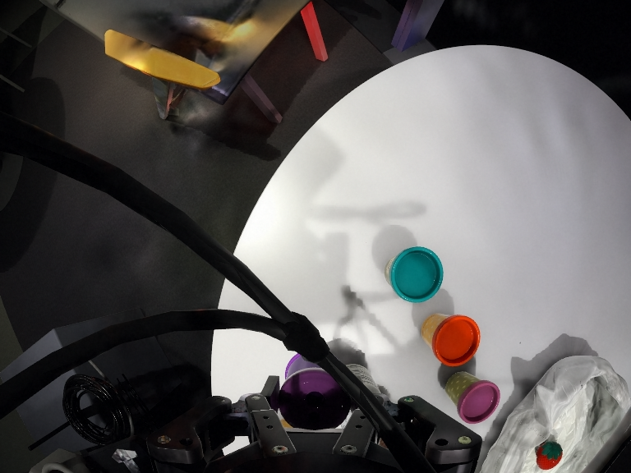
Which is farther from the spot the photo was taken from, the surface at x=94, y=125 or the surface at x=194, y=323? Tell me briefly.
It would be the surface at x=94, y=125.
Which is nearest the camera out of the surface at x=168, y=433 and the surface at x=99, y=73? Tell me briefly.
That would be the surface at x=168, y=433.
Order the surface at x=36, y=424 and the surface at x=189, y=137 by distance to the camera: which is closest? Tell me briefly.
the surface at x=36, y=424
Camera-to-surface at x=305, y=420 range? Tell me briefly.
Maybe 0.163 meters.
